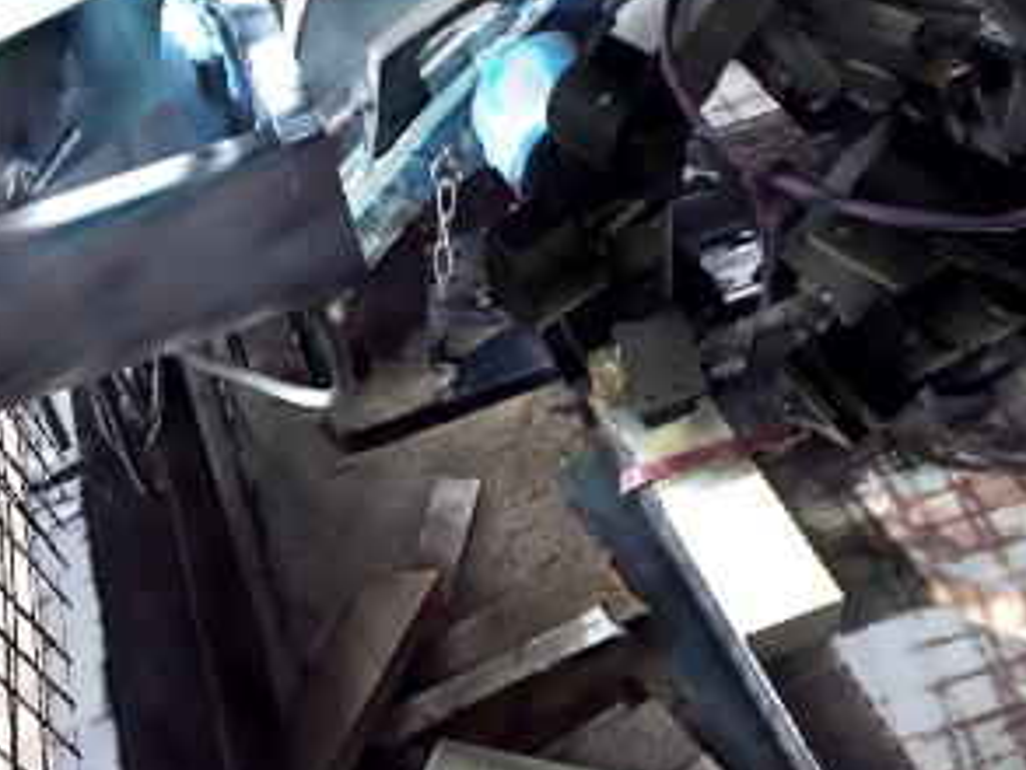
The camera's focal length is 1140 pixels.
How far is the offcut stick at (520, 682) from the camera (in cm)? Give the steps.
Actual size ≈ 18.1 cm
Edge pixels: (357, 760), (626, 632)
Size in pixels = sqrt((626 - 357)^2 + (760 - 632)^2) = 298 px
Depth = focal length * actual size / size in pixels = 1140 * 18.1 / 298 = 69.2 cm
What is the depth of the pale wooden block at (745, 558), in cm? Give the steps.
Actual size ≈ 7.2 cm
Edge pixels: (708, 581), (798, 528)
Size in pixels = sqrt((798 - 708)^2 + (581 - 528)^2) = 104 px
Depth = focal length * actual size / size in pixels = 1140 * 7.2 / 104 = 78.9 cm
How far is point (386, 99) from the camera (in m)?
0.856
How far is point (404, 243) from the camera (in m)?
0.909
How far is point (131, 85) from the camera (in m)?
0.332
